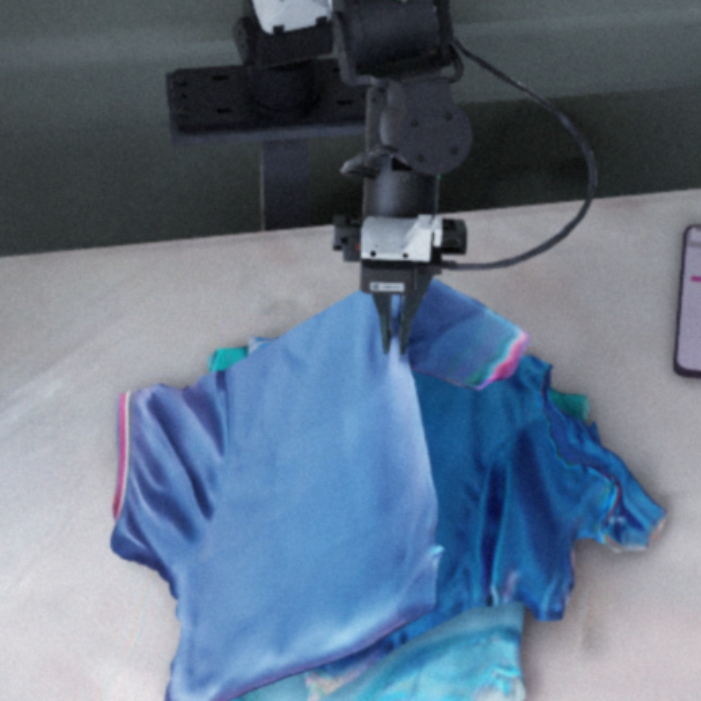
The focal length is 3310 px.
camera-to-point (x=262, y=587) distance: 2.63 m
depth of point (x=265, y=617): 2.61 m
point (x=119, y=431) depth estimate: 2.79 m
point-to-point distance point (x=262, y=587)–point (x=418, y=495): 0.17 m
point-to-point distance point (x=265, y=617)–point (x=410, y=607): 0.17 m
point (x=418, y=495) distance to camera: 2.54 m
point (x=410, y=607) distance from lens: 2.48 m
distance from camera to point (x=189, y=505): 2.72 m
